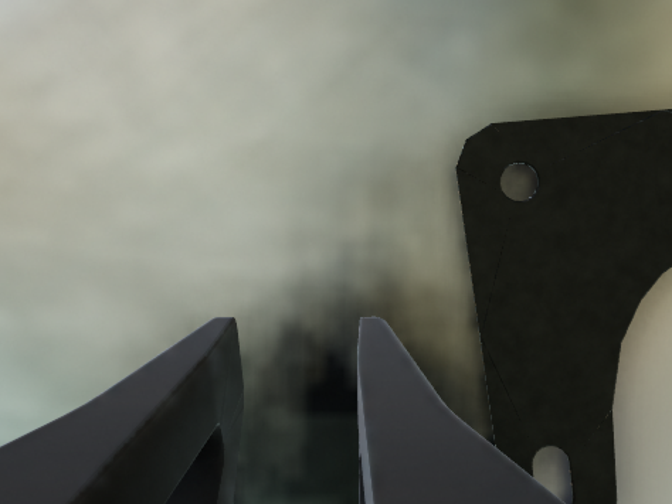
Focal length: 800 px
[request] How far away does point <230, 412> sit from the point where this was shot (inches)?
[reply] 3.9 in
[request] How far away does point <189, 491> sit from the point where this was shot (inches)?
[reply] 3.6 in
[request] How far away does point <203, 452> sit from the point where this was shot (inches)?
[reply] 3.7 in
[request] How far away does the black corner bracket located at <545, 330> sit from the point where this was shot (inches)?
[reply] 5.2 in
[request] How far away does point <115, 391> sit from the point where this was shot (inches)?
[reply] 2.9 in
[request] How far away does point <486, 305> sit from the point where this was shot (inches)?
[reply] 5.2 in
